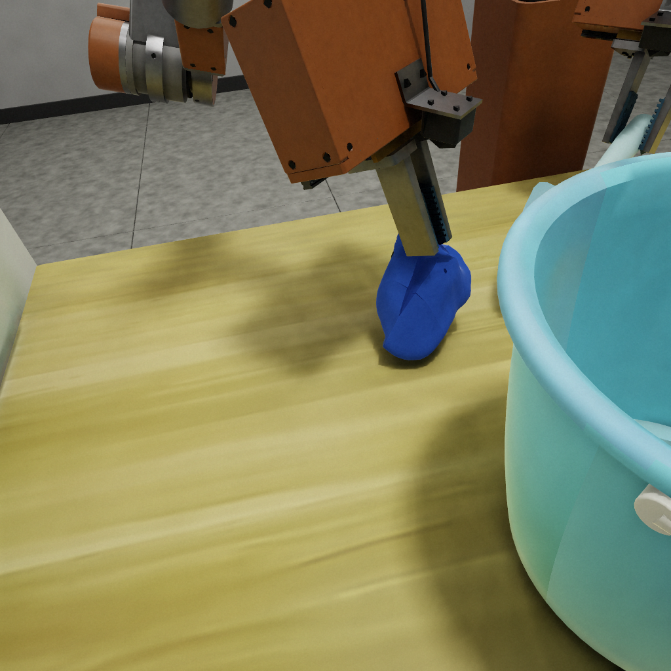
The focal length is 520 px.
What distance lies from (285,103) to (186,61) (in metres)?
0.262

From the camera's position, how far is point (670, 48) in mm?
388

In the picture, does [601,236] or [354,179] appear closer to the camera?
[601,236]

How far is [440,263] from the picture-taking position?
0.371 meters

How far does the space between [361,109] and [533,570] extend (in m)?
0.253

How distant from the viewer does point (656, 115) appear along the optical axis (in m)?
0.430

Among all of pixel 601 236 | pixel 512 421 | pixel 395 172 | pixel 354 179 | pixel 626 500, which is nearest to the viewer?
pixel 626 500

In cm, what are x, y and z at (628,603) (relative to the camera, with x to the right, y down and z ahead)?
(11.0, 10.1, 19.7)

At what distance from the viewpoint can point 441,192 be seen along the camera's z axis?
6.876ft

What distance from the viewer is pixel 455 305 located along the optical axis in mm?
396

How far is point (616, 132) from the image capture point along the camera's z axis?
1.490 feet

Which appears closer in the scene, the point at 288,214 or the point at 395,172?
the point at 395,172

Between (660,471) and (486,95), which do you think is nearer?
(660,471)

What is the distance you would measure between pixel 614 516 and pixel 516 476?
0.227 feet

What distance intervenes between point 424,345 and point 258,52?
0.224m

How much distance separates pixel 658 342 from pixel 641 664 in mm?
175

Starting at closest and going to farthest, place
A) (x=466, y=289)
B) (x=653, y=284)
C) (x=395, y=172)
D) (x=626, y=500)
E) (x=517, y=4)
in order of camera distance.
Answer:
(x=626, y=500) < (x=653, y=284) < (x=395, y=172) < (x=466, y=289) < (x=517, y=4)

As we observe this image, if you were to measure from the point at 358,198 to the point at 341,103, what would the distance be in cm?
189.7

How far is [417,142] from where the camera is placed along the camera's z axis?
1.091 ft

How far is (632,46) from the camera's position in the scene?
0.426 m

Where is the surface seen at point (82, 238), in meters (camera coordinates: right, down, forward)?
(-0.976, -0.373, 2.024)

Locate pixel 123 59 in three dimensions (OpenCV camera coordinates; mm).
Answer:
(-195, -254, 483)

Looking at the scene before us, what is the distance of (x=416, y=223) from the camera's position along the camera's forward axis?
0.345 meters
